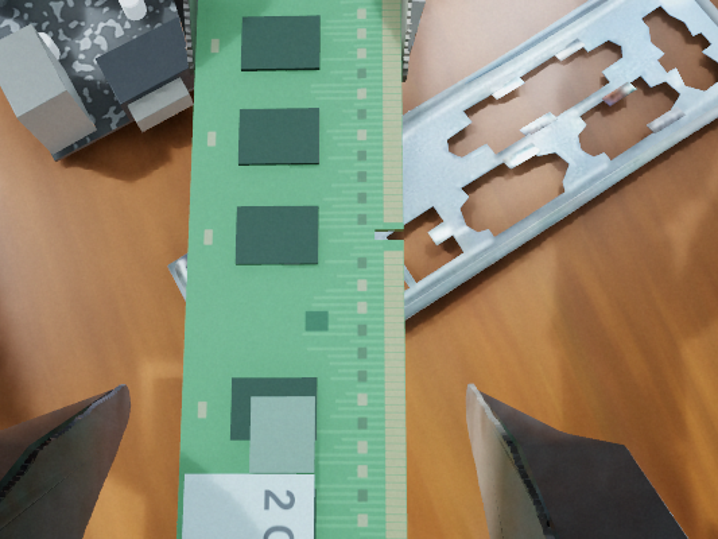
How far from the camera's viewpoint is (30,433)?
9.2 cm

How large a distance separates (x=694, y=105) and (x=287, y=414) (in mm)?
183

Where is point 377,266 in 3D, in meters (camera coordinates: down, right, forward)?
(0.000, 0.003, 0.118)

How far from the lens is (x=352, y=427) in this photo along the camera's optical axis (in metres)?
0.114

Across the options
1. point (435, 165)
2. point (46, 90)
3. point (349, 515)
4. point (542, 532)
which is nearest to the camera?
point (542, 532)

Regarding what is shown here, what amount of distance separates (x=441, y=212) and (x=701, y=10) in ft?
0.326

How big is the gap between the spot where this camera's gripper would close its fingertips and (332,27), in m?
0.054

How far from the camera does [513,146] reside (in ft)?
0.802

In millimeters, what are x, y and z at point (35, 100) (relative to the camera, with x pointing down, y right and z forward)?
(-42, -81, 215)

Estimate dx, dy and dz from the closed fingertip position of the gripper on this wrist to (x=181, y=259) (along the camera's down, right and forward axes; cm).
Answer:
(-2.2, -4.0, 11.2)

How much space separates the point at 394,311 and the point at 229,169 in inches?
1.22

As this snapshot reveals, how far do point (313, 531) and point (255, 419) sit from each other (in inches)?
0.64

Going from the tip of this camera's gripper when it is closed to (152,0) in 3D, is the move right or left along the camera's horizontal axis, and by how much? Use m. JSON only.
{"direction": "left", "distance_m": 0.052}

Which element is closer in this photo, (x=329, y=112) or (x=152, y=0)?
(x=329, y=112)

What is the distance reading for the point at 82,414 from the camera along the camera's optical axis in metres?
0.104

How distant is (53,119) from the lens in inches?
8.84

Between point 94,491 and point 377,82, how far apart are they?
6.7 centimetres

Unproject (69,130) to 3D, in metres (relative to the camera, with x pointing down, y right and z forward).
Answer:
(-0.038, -0.079, 0.235)

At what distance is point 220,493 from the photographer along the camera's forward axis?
11.2 cm

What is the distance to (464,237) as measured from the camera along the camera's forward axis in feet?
0.780

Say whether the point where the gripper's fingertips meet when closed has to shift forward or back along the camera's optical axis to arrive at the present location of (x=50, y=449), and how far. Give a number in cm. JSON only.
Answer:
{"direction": "back", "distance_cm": 3.2}

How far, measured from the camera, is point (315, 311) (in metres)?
0.117

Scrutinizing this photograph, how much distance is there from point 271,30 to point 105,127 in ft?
0.437

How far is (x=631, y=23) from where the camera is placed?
9.97 inches

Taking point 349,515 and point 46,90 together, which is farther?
point 46,90

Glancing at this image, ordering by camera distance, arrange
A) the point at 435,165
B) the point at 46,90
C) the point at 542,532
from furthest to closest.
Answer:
1. the point at 435,165
2. the point at 46,90
3. the point at 542,532

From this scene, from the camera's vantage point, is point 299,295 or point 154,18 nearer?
point 299,295
